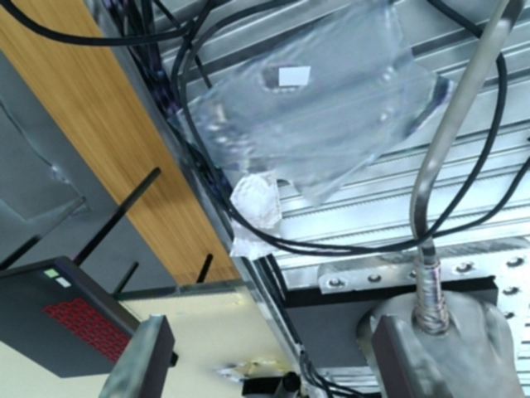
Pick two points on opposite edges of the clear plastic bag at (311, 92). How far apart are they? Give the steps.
Real size ≈ 12.8 cm
Endpoints: (276, 45), (367, 166)
Size in pixels = sqrt((367 - 276)^2 + (166 - 45)^2) = 151 px
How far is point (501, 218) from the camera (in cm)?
27.5
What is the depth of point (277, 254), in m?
0.344
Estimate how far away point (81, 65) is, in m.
0.999
